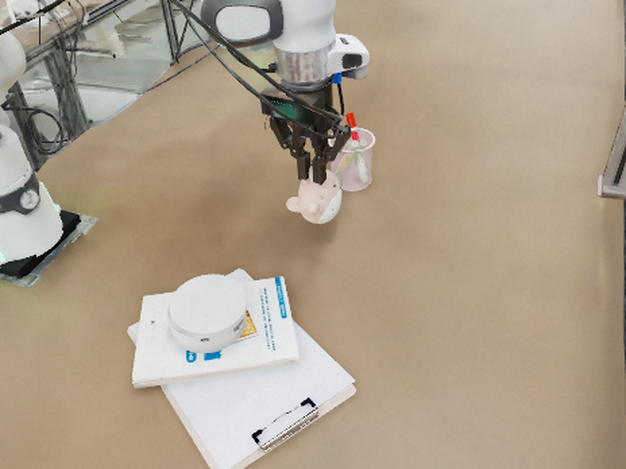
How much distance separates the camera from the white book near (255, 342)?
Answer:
~0.859 meters.
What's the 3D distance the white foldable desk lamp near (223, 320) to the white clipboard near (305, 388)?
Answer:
~0.150 meters.
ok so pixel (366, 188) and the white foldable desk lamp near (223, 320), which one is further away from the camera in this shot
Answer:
Pixel (366, 188).
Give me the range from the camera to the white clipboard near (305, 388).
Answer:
~0.817 meters.
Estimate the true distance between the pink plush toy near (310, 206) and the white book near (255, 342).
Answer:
~0.246 meters.
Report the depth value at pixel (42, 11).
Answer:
~0.794 meters.
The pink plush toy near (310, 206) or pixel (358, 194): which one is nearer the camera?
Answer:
The pink plush toy near (310, 206).
